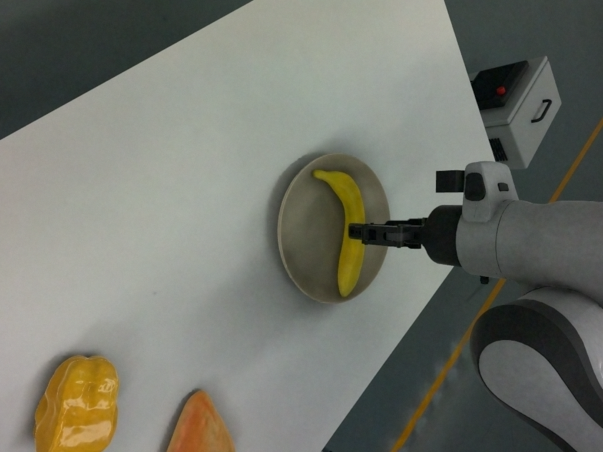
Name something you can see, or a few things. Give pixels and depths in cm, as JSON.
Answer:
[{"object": "yellow pepper", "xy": [72, 411], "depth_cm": 40.1}, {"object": "yellow banana", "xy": [355, 259], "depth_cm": 64.3}]

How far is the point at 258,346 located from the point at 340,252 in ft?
0.621

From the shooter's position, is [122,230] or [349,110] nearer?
[122,230]

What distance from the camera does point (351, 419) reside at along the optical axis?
6.174 feet

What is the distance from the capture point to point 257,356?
0.587 meters

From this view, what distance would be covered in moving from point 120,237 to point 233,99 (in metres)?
0.220

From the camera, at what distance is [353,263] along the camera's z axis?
0.641m

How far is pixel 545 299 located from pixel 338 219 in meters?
0.323

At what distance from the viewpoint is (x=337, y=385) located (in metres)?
0.686

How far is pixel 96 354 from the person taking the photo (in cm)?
45.9

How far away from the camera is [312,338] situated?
2.128 ft

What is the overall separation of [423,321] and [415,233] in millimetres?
1776

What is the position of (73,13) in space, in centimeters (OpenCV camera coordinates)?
(-60.2, -56.3, 113.2)

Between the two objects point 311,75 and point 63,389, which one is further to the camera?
point 311,75

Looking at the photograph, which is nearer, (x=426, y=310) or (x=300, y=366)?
(x=300, y=366)

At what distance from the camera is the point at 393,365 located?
6.685 feet

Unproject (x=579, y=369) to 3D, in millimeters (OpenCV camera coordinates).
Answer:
(218, 113, 336)

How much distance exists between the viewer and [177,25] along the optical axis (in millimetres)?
1305
